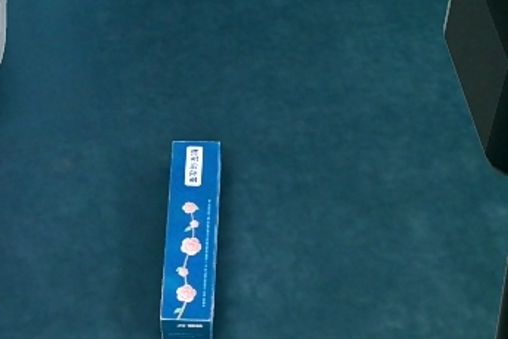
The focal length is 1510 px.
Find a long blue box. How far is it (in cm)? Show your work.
Position in the image: (184, 260)
Edges: (166, 240), (216, 243)
Span in the image = sqrt((216 - 166)^2 + (243 - 240)^2) = 50 px
Physical span ≈ 5.1 cm
Distance from the camera = focal length * physical span / span in the image = 1510 * 5.1 / 50 = 154.0 cm
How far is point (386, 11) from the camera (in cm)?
171.5
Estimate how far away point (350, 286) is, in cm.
154.5
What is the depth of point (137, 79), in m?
1.70
